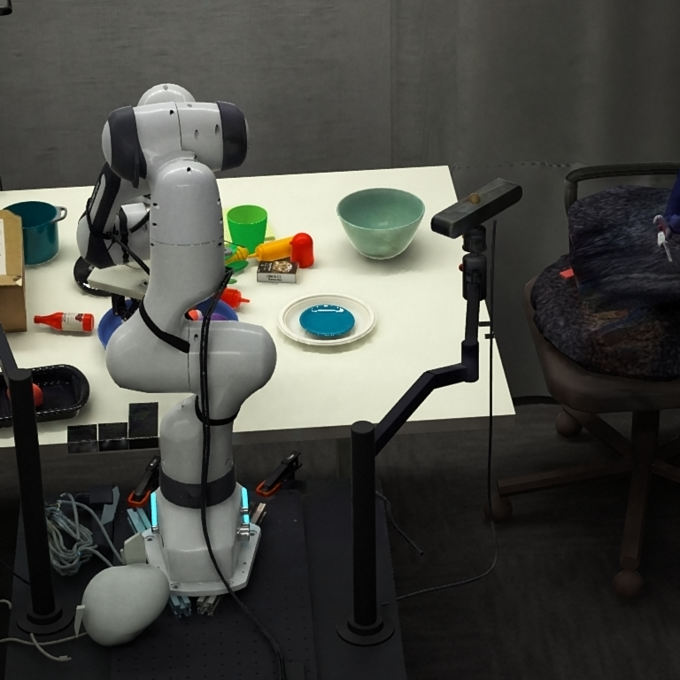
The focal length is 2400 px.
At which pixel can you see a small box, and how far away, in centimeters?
(289,274), 442.8 centimeters

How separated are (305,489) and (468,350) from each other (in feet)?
1.434

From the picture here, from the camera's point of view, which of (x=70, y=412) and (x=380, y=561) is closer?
(x=380, y=561)

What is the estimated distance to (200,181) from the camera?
3.480 metres

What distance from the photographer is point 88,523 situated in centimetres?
388.0

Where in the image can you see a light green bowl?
[379, 233]

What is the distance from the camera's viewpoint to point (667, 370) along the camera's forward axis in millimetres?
4640

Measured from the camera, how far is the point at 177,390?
11.775ft

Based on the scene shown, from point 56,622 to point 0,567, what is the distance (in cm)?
136.7

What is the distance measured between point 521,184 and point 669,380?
2.305 feet

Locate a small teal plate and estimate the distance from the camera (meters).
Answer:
(336, 320), 4.309 meters

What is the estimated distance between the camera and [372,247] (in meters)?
4.466

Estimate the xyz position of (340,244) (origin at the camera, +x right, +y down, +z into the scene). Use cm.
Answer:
(0.1, -18.1, 456.0)

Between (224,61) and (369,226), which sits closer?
(369,226)

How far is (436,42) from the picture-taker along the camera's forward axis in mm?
4954

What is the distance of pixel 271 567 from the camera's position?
3.750m

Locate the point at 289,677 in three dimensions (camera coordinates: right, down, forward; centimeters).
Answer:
(-7.3, 49.5, 351.1)

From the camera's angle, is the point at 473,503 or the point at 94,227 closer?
the point at 94,227

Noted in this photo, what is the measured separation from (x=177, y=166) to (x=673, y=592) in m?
1.829

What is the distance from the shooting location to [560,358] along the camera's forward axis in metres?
4.765
